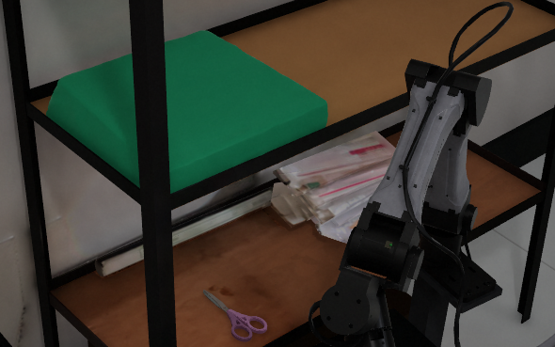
**Question:** Give the range difference of the purple scissors seen at (245, 325) relative to point (169, 258). In m, please.
**Answer:** 0.30

**Question:** Where along the depth axis is the long whitish strip seen at (191, 226), counting from the camera in m?
**Answer:** 1.94

**Question:** Need depth of point (116, 290) from the camera. In m, please.
**Answer:** 1.84

**Question:** The long whitish strip seen at (191, 226) is how far from the purple scissors seen at (245, 325) in m?
**Answer:** 0.24

**Question:** Camera distance of point (153, 121) in m?
**Answer:** 1.34

**Question:** Camera-to-point (99, 142) range in m?
**Answer:** 1.49

**Question:** Is the gap between the camera and point (397, 304) smaller than 1 m?
**Answer:** no

**Question:** what is distance of point (504, 163) to the camera
In m, please.
**Answer:** 2.19

